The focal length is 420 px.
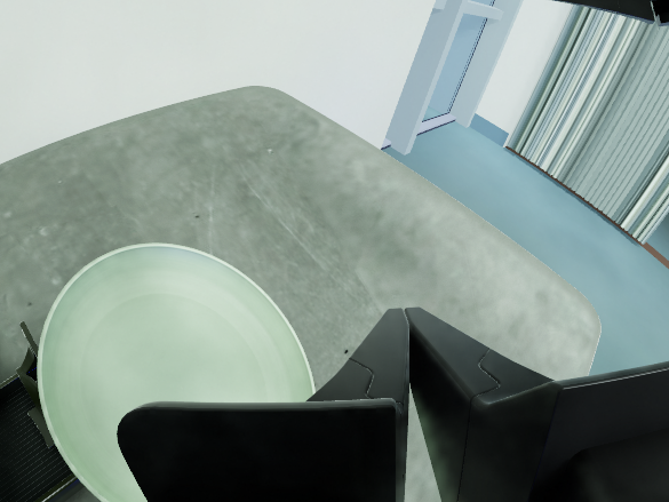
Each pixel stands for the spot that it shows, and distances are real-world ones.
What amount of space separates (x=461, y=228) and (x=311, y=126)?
317 millimetres

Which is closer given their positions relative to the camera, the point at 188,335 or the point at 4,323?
the point at 188,335

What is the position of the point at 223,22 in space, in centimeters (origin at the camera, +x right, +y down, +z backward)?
(-19.6, -40.1, -65.1)

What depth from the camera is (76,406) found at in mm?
203

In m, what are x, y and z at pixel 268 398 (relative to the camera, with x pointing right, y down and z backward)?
(-0.050, 0.110, -0.300)

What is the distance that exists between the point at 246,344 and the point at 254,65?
64.6 centimetres

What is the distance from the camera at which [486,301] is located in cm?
50.7

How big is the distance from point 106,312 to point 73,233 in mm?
237

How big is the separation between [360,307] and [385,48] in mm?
896

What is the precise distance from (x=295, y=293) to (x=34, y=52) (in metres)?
0.481

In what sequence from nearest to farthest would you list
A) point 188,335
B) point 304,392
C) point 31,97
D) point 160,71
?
1. point 188,335
2. point 304,392
3. point 31,97
4. point 160,71

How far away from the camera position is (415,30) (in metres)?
1.130

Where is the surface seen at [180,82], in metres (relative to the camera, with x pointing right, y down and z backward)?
(-0.270, -0.295, -0.668)

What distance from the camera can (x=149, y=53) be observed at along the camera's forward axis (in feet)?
1.904

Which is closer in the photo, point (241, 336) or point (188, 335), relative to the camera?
point (188, 335)

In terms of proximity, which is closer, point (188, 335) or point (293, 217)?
point (188, 335)

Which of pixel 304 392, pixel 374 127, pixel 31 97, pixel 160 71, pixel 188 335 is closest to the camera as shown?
pixel 188 335

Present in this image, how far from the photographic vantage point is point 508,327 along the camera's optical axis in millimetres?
483

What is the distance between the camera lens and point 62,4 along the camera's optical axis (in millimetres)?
415

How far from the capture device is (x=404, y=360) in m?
0.072

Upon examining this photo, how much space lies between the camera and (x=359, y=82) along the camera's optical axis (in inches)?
43.33

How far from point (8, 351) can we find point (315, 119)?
614 millimetres

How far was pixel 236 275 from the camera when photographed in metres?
0.317
